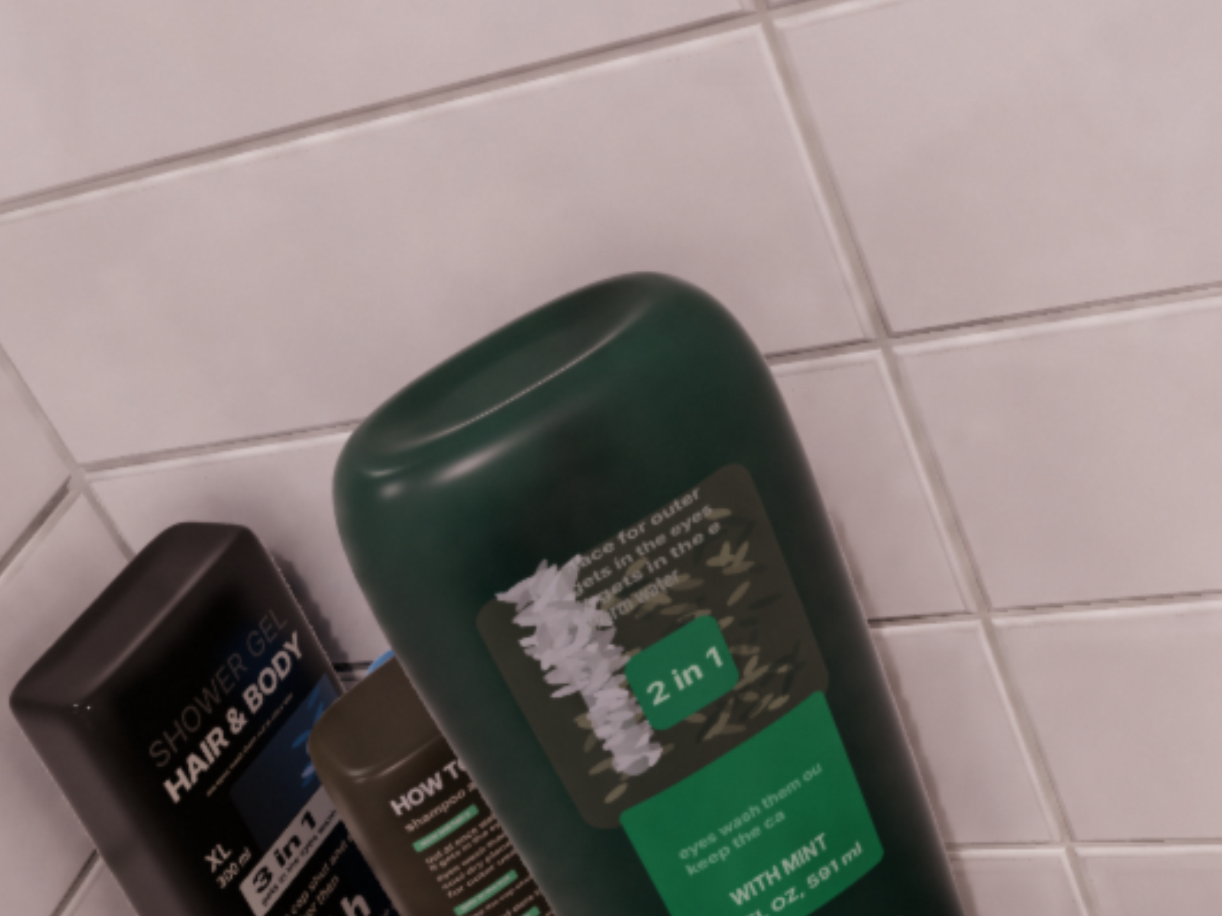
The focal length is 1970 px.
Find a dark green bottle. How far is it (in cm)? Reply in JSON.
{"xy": [583, 565], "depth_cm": 34.5}
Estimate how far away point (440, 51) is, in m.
0.391
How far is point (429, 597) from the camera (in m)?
0.344
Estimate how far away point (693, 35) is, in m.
0.372
